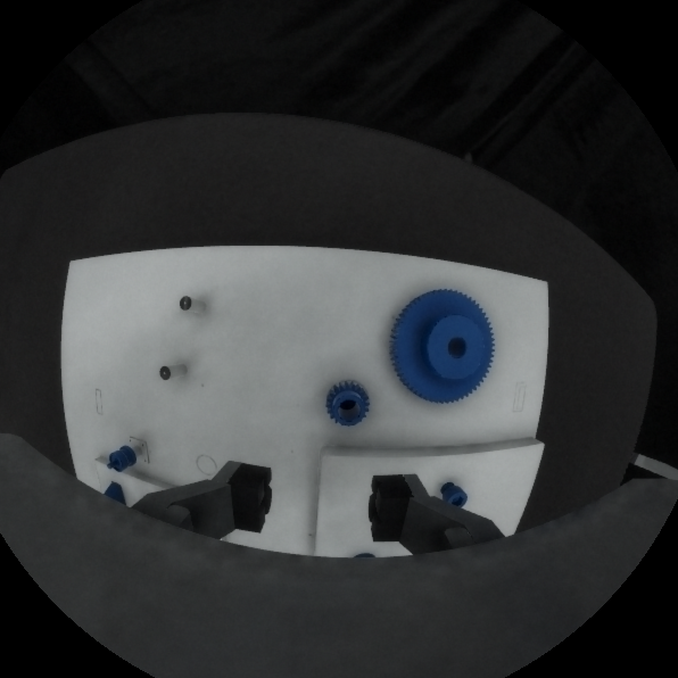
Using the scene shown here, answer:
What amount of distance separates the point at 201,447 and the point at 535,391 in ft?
0.73

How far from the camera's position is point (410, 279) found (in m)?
0.14

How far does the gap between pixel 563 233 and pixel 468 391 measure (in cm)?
17.1

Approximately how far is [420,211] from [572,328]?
15.6 cm

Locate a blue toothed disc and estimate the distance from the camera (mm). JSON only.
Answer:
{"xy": [426, 380], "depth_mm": 134}

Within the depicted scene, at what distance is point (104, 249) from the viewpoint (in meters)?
0.15

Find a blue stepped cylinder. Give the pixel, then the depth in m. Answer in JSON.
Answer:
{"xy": [125, 453], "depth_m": 0.120}

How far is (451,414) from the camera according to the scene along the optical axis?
0.14 meters

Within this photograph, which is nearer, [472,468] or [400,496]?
[400,496]

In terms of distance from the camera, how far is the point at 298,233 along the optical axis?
15.0 centimetres

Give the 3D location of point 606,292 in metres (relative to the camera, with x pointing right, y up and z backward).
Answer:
(0.258, 0.042, -0.158)

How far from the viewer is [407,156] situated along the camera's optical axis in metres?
0.15

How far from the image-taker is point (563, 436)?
156 mm

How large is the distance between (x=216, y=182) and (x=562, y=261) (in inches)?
10.75

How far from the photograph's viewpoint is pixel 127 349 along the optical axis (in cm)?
13.9

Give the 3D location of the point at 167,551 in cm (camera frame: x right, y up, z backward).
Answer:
(-2.5, -3.2, -2.5)

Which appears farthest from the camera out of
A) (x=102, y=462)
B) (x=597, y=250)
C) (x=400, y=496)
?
(x=597, y=250)

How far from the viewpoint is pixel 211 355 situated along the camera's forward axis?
0.14 meters

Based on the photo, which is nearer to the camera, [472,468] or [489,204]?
[472,468]
